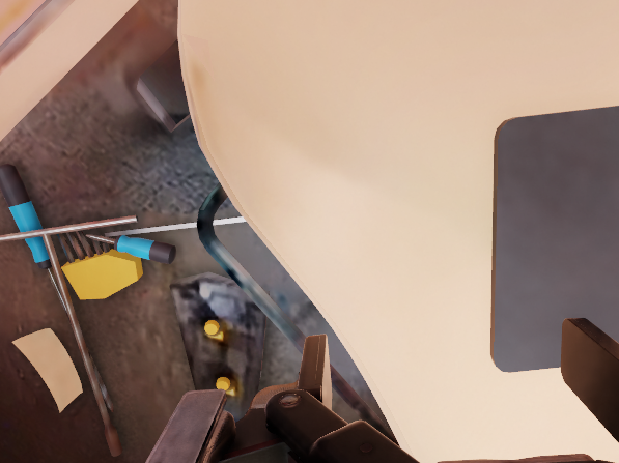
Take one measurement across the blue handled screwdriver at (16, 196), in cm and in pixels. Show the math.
Actual size ≈ 6.8 cm
Opposite edges: (1, 164), (33, 230)
Size in the image = √((33 − 1)² + (230 − 164)²) = 73 px
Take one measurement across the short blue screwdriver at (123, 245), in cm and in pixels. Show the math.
Actual size ≈ 8.8 cm
Opposite edges: (91, 239), (176, 255)
Size in the image = √((176 − 91)² + (255 − 239)²) = 86 px
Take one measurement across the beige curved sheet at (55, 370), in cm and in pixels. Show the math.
Actual size ≈ 8.7 cm
Opposite edges: (30, 333), (74, 398)
Size in the image = √((74 − 30)² + (398 − 333)²) = 78 px
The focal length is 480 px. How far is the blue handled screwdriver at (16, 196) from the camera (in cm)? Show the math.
Depth = focal length × actual size ÷ size in the image = 480 × 6.8 ÷ 73 = 44.7 cm
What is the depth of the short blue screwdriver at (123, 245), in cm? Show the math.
Depth = focal length × actual size ÷ size in the image = 480 × 8.8 ÷ 86 = 49.1 cm
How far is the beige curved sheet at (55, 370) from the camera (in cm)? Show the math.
Depth = focal length × actual size ÷ size in the image = 480 × 8.7 ÷ 78 = 53.5 cm
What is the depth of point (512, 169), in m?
0.209
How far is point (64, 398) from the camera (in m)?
0.542
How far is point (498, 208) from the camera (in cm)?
21.3
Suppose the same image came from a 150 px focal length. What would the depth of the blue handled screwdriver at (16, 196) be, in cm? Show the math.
Depth = focal length × actual size ÷ size in the image = 150 × 6.8 ÷ 73 = 14.0 cm
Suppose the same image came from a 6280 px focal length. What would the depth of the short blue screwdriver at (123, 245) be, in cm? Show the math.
Depth = focal length × actual size ÷ size in the image = 6280 × 8.8 ÷ 86 = 642.6 cm
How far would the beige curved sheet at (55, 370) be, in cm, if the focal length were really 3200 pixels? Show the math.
Depth = focal length × actual size ÷ size in the image = 3200 × 8.7 ÷ 78 = 356.9 cm
